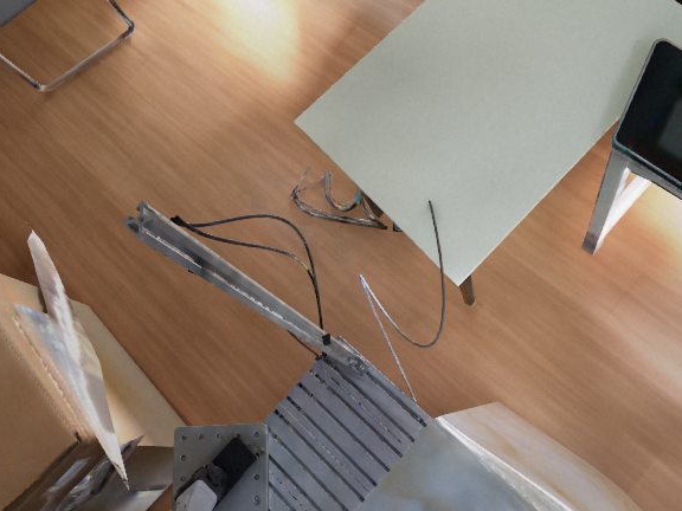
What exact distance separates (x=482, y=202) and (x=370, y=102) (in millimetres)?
388

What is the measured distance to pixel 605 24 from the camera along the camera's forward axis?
154.9 centimetres

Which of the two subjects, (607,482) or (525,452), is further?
(607,482)

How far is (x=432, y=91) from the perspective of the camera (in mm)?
1608

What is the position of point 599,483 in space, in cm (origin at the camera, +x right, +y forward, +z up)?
(66.4, 172.8, -58.6)

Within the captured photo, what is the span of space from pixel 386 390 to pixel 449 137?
60.7 cm

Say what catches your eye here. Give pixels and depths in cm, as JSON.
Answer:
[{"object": "black box", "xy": [664, 134], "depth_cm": 139.8}]

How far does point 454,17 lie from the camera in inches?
65.08

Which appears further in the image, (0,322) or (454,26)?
(0,322)

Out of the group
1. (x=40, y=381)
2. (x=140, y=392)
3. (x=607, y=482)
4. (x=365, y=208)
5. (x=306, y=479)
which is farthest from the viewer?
(x=365, y=208)

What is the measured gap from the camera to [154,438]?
1.958 meters

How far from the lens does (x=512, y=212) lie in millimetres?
1474

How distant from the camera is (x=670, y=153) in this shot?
138.4 cm

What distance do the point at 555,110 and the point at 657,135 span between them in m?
0.221

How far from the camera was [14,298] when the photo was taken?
1989 mm

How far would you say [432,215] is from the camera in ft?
4.856

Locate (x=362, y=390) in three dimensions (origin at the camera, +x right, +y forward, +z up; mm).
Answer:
(47, 1419, -292)

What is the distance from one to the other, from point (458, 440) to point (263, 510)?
43.6 cm
